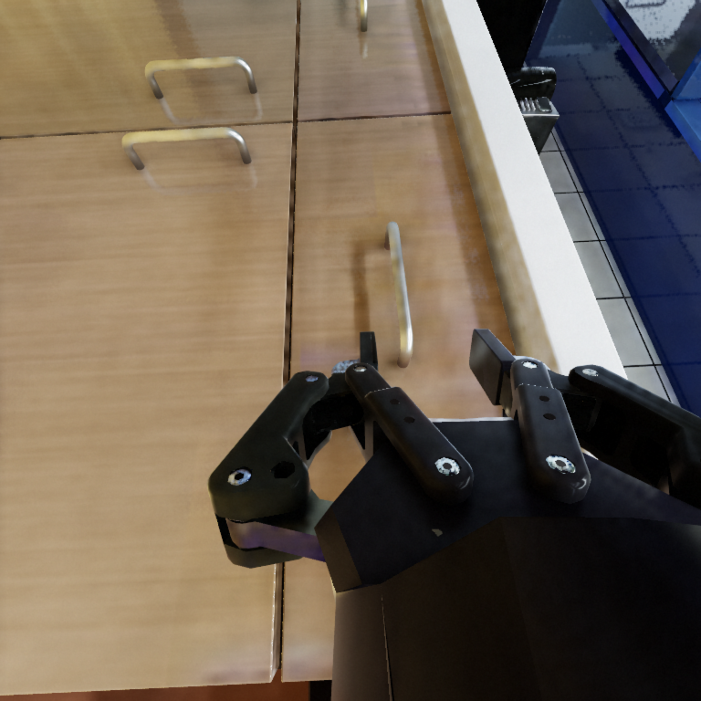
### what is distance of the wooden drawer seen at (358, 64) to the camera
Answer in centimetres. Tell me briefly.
Around 37.8 cm.

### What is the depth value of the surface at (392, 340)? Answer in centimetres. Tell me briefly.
23.9 cm from the camera.

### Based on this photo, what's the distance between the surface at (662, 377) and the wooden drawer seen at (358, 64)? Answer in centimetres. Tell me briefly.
About 97.5 cm, straight-line.

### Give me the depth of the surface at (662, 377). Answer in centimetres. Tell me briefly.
The depth is 83.6 cm.

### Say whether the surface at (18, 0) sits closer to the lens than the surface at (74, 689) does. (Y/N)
N

